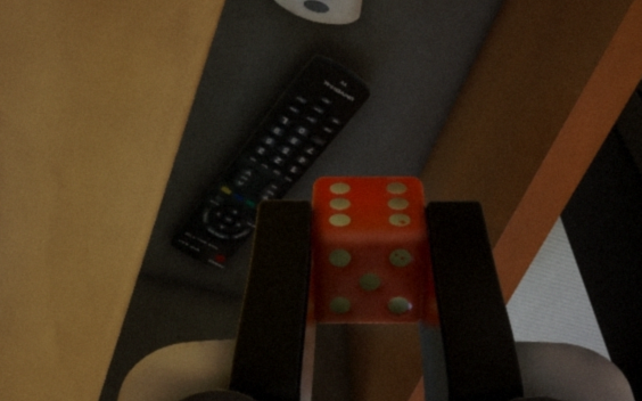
[request] Estimate how far from the lens the black tv remote at (243, 186) is. Use metres.
[reply] 0.716
[request] Is the spot at (48, 324) located more distant from the camera compared to the spot at (612, 240)?
[reply] no
[request] I want to know how far the spot at (133, 333) is from the camera. Use metres.
[reply] 0.735
[request] Taking the spot at (23, 252) as the reference, how far behind it is the spot at (265, 29) in depth, in metres?
[reply] 0.467
[request] From the black tv remote at (243, 186), how far is the spot at (612, 240), in metres?
[reply] 0.297
